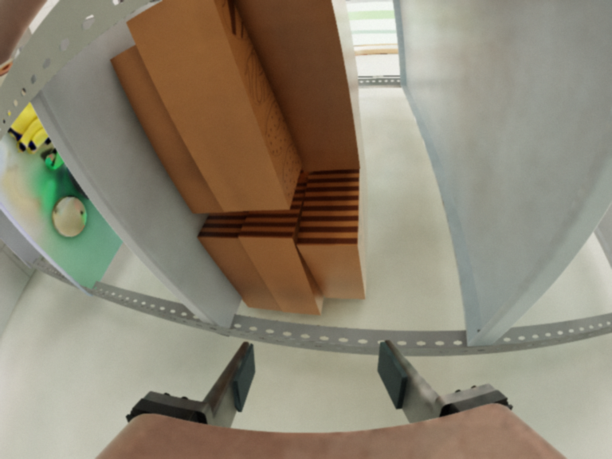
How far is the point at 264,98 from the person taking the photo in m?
0.17

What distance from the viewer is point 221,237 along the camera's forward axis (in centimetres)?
28.4

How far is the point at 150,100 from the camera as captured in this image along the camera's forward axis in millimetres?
179

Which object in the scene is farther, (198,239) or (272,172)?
(198,239)

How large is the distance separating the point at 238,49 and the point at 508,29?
0.26 meters

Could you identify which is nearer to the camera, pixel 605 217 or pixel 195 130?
pixel 195 130

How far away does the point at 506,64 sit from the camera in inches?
7.34

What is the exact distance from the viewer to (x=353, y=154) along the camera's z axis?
239mm

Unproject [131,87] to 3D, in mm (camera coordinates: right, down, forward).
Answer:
(-147, -120, 169)

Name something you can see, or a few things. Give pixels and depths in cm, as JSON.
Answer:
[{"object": "brown cardboard box", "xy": [332, 192], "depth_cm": 28.8}]

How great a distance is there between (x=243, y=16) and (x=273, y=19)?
20mm

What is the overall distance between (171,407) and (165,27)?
0.622 feet

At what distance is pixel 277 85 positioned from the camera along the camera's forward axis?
0.582ft

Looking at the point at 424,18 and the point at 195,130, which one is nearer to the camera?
the point at 195,130

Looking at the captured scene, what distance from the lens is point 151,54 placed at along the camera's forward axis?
124 mm

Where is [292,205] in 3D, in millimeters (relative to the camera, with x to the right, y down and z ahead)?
(-15, -26, 290)

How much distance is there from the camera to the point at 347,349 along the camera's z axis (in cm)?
29.5

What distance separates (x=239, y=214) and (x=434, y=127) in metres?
0.52
